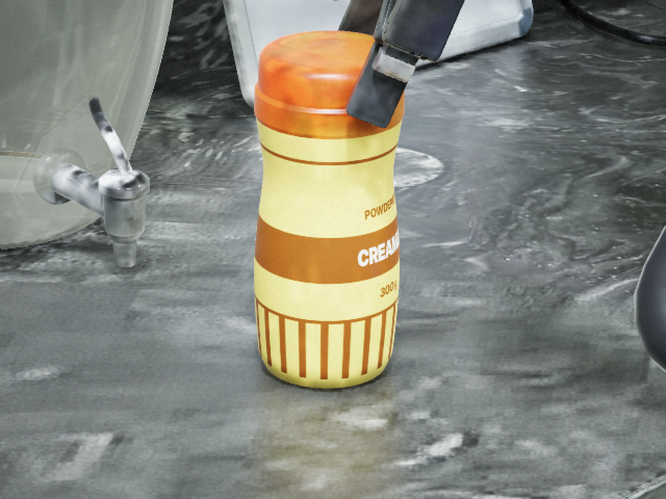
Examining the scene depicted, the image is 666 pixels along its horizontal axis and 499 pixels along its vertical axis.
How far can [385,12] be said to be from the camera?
103.5 centimetres

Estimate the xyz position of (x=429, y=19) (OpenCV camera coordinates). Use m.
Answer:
(0.044, -0.104, 1.012)

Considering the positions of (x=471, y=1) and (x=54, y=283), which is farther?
(x=471, y=1)

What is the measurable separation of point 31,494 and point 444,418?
0.691ft

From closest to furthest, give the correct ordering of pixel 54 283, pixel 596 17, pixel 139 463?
1. pixel 139 463
2. pixel 54 283
3. pixel 596 17

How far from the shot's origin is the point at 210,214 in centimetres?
134.4

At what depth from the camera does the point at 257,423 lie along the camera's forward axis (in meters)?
1.101

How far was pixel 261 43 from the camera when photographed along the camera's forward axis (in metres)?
1.495

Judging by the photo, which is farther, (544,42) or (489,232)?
(544,42)

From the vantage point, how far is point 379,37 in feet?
3.393

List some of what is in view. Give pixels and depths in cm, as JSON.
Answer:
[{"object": "creamer bottle", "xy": [309, 224], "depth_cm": 109.6}]

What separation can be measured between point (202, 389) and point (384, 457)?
0.114 meters

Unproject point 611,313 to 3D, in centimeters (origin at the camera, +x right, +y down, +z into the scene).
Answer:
(15.2, 3.5, 122.4)

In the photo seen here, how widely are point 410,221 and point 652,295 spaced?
0.585 meters

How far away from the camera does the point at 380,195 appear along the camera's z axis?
110.3cm

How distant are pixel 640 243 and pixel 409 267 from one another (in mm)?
142

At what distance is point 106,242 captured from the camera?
130.3cm

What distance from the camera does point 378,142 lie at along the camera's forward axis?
1.085m
